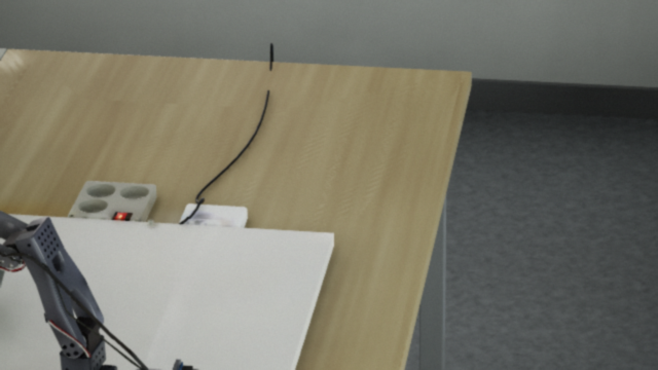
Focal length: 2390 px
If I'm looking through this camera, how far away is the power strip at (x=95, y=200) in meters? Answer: The camera is separated from the power strip at (x=95, y=200) by 3.11 m.
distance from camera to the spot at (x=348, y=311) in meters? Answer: The range from the camera to the spot at (x=348, y=311) is 2.88 m.
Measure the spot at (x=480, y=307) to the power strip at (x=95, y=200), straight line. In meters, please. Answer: The estimated distance from the power strip at (x=95, y=200) to the spot at (x=480, y=307) is 1.40 m.
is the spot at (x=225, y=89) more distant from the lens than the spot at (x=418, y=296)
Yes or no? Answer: yes
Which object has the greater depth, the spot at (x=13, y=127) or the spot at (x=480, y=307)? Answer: Of the spot at (x=13, y=127) and the spot at (x=480, y=307), the more distant from the viewpoint is the spot at (x=480, y=307).
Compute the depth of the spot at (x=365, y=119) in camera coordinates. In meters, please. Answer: In this image, the depth of the spot at (x=365, y=119) is roughly 3.36 m.
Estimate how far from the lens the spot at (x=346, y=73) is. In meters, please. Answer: From where the picture was taken, the spot at (x=346, y=73) is about 3.50 m away.
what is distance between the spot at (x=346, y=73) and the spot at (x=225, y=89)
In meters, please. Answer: The distance separating the spot at (x=346, y=73) and the spot at (x=225, y=89) is roughly 0.18 m.
